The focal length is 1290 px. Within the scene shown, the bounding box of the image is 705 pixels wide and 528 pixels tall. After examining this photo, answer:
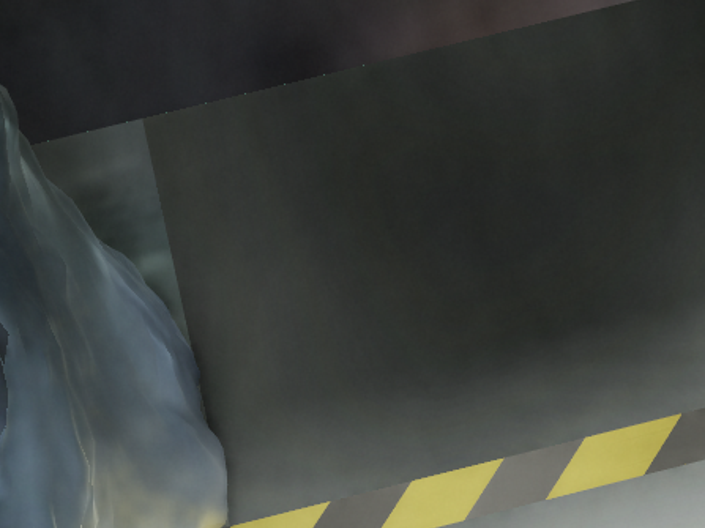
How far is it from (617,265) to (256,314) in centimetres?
30.7

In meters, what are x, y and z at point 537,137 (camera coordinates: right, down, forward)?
(0.158, -0.108, 1.103)

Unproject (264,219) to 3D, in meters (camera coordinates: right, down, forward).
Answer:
(-0.074, -0.037, 1.115)

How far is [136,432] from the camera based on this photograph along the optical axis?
2.548 ft

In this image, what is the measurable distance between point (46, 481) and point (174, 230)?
593 millimetres

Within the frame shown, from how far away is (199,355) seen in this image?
3.602ft

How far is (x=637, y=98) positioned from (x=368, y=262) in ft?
0.892

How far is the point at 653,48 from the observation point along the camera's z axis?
110.8 centimetres

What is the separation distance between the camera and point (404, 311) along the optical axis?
3.563 ft

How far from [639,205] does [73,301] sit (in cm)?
55.9

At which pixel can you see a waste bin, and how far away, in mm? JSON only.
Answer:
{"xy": [67, 399], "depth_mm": 571}

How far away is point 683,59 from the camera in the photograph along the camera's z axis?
1.103 metres

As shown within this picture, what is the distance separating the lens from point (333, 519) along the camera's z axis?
1.056 meters

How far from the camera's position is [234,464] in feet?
3.531

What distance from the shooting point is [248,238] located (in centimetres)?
111.3
